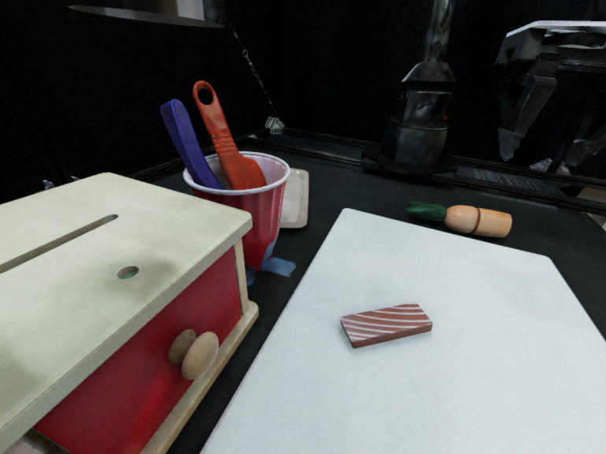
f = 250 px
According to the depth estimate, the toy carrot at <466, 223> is 13.8 in from the camera.
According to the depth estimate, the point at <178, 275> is 4.6 in from the camera.
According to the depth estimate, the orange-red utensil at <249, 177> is 10.7 in from the camera.
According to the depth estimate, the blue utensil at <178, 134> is 8.5 in from the camera.
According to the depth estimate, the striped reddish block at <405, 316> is 8.5 in from the camera.
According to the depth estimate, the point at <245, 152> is 10.8 in from the camera.
